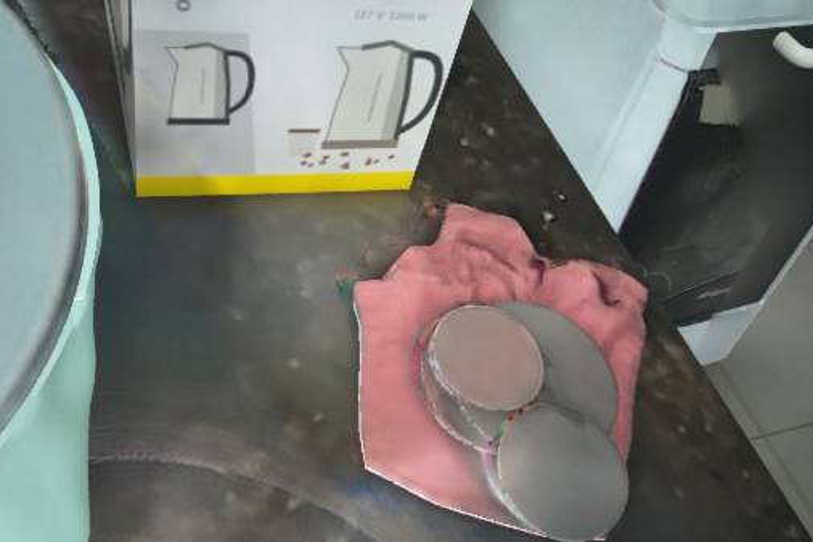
width check, the pinkish-grey disc at (503, 375) vs 25 mm: is it wider
Yes or no?
Answer: Yes
camera to the pinkish-grey disc at (503, 375) distance pls
I need it in mm. Leave out the unit.
Answer: 412
